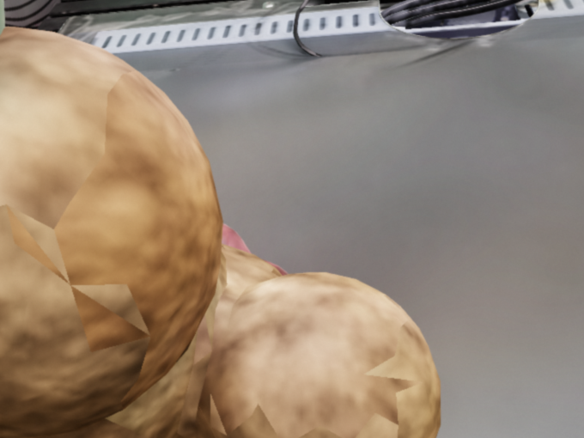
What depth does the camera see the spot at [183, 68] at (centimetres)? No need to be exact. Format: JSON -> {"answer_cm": 44}
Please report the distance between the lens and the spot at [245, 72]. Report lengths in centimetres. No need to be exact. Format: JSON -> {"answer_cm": 42}
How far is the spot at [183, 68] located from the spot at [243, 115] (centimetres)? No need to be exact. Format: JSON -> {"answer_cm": 8}
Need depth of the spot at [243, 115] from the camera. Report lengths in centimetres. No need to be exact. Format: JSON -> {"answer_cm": 38}
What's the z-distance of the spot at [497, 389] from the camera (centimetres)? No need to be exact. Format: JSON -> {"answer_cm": 23}
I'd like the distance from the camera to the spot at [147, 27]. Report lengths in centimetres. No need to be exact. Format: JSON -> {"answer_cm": 49}
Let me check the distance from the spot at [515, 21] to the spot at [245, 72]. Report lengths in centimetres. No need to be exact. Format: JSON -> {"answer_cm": 17}
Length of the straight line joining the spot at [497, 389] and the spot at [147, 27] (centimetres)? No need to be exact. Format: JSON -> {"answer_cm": 37}
